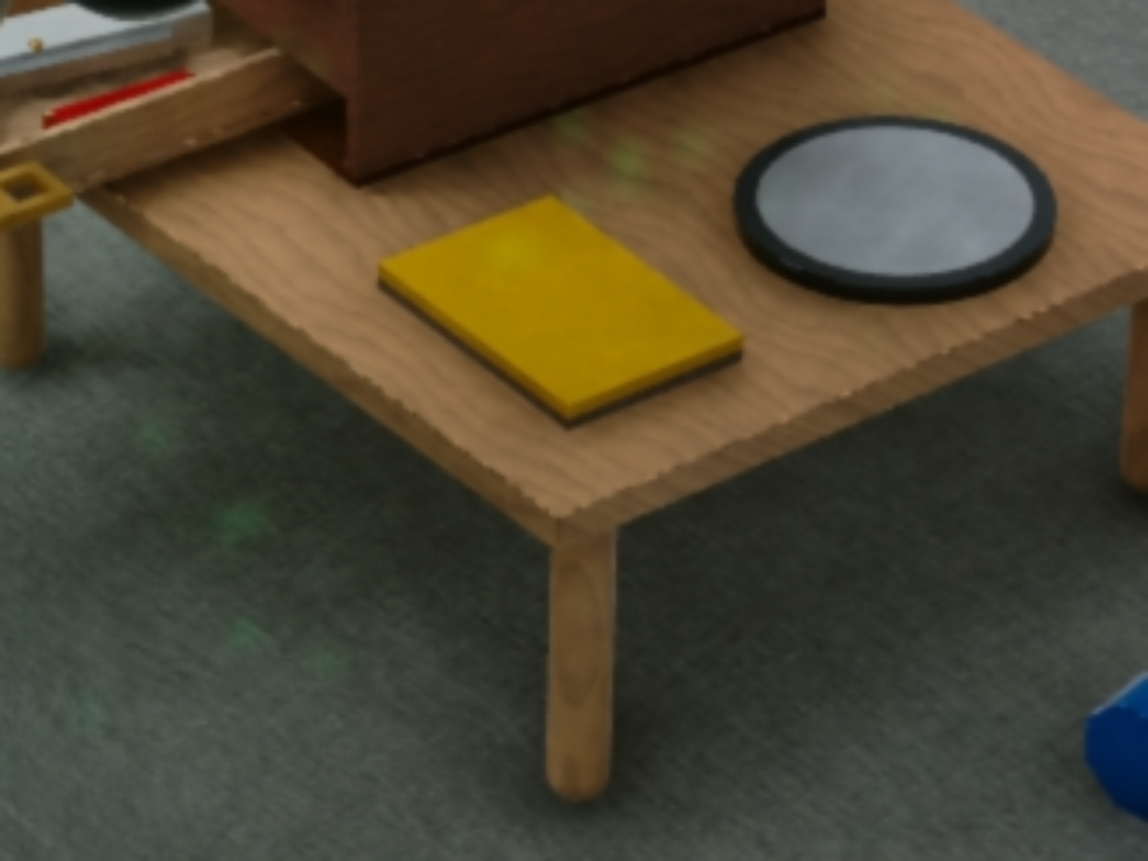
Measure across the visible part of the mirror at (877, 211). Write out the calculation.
Real size: about 7.2 cm
Endpoints: (732, 211), (1056, 211)
Apparent size = 1056 - 732 = 324 px
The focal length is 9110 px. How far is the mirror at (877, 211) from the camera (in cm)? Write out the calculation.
Distance from the camera = focal length * real size / apparent size = 9110 * 7.2 / 324 = 202.4 cm
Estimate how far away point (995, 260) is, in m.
2.008
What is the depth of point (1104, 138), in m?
2.059
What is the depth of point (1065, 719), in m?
2.012
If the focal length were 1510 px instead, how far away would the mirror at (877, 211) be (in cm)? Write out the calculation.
Distance from the camera = focal length * real size / apparent size = 1510 * 7.2 / 324 = 33.6 cm
